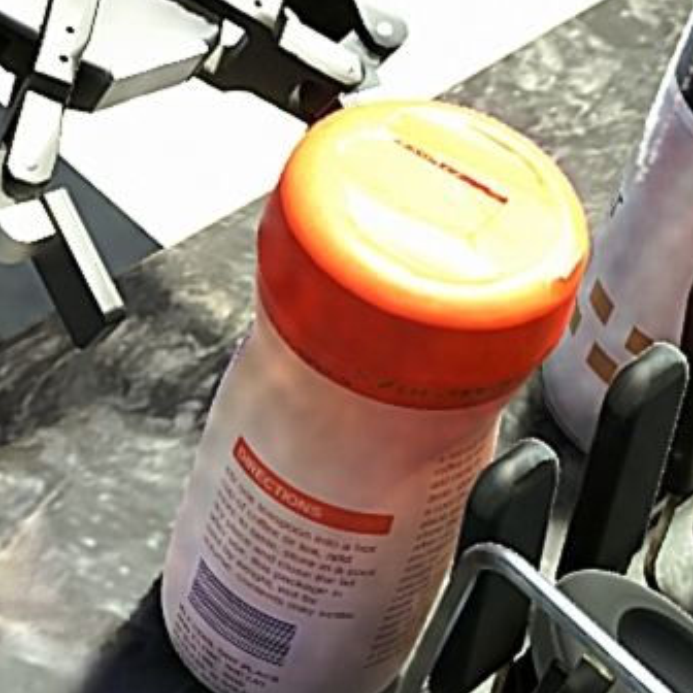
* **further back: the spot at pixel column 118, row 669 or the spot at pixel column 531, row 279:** spot at pixel column 118, row 669
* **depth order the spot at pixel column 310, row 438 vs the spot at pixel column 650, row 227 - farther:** spot at pixel column 650, row 227
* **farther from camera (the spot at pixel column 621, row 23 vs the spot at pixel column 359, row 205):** spot at pixel column 621, row 23
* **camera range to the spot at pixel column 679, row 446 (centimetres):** 53
